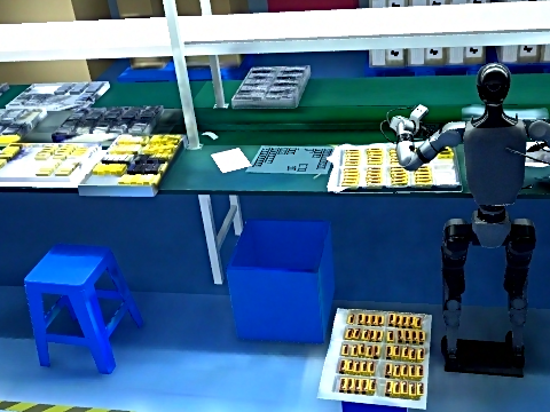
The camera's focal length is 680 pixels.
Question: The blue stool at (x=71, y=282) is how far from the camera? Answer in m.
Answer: 2.86

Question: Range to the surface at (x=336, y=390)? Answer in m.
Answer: 2.51

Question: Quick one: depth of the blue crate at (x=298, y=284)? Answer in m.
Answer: 2.89

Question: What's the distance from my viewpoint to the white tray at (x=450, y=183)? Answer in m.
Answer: 2.62

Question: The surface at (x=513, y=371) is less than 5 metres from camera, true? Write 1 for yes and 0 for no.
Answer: 1

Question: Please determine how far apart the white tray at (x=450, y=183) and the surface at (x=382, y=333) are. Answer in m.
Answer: 0.65

